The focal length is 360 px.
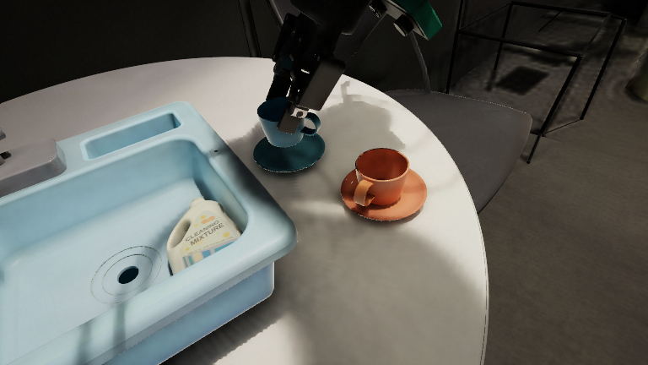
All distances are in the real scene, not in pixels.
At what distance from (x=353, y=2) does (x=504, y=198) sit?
178.8cm

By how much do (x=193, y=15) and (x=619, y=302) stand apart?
6.192ft

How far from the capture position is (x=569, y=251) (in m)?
1.58

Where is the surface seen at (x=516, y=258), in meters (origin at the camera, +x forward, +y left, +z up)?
(1.581, -0.857, -0.336)

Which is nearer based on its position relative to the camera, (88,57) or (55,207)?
(55,207)

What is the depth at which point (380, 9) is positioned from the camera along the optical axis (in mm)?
412

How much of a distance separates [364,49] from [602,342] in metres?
1.59

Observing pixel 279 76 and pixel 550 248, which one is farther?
pixel 550 248

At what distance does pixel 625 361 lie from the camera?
1236 millimetres

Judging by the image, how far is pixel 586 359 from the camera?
1.25m

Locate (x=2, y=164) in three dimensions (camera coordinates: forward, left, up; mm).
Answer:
(319, 288, 16)

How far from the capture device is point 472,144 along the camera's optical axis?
0.92m

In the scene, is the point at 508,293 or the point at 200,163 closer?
the point at 200,163

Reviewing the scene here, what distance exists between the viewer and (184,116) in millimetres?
391

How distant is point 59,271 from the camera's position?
31.9cm

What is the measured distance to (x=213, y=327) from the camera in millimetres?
293

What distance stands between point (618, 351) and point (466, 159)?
40.39 inches
